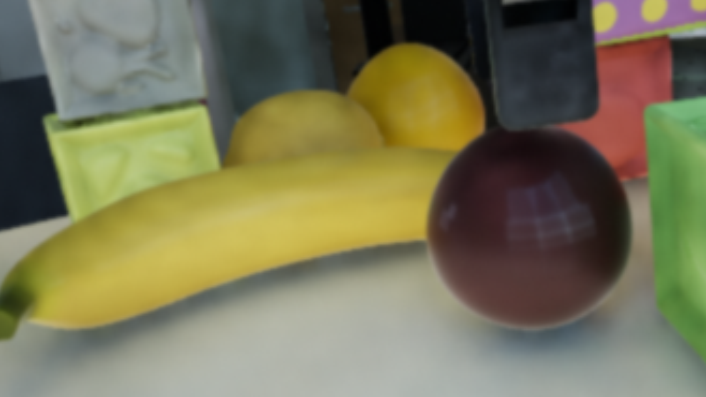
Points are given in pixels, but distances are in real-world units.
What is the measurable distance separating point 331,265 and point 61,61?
0.13 m

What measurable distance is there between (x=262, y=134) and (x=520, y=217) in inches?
6.39

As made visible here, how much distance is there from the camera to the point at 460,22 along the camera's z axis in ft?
4.42

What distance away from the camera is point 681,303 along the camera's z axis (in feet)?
0.78

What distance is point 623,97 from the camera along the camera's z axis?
37.6 centimetres

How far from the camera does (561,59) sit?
0.20 meters

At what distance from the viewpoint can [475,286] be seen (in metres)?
0.24

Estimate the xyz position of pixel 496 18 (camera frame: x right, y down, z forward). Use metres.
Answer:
(0.030, -0.037, 0.202)

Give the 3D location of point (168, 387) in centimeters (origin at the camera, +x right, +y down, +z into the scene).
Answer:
(-4.8, 5.0, 26.0)

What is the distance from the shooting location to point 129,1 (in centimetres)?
37.1

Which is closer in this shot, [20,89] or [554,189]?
[554,189]

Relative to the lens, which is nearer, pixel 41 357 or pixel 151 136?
pixel 41 357

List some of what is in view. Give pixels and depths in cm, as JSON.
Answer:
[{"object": "dark red plum", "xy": [556, 194], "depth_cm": 23.0}, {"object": "grey block", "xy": [123, 54], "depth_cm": 37.5}, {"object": "yellow banana", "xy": [84, 286], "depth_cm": 29.0}]

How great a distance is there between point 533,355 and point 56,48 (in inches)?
8.67

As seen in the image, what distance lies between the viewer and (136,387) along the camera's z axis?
264 millimetres

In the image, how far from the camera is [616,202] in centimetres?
23.8

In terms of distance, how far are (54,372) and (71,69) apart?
0.13 metres

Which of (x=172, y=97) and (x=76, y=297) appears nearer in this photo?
(x=76, y=297)
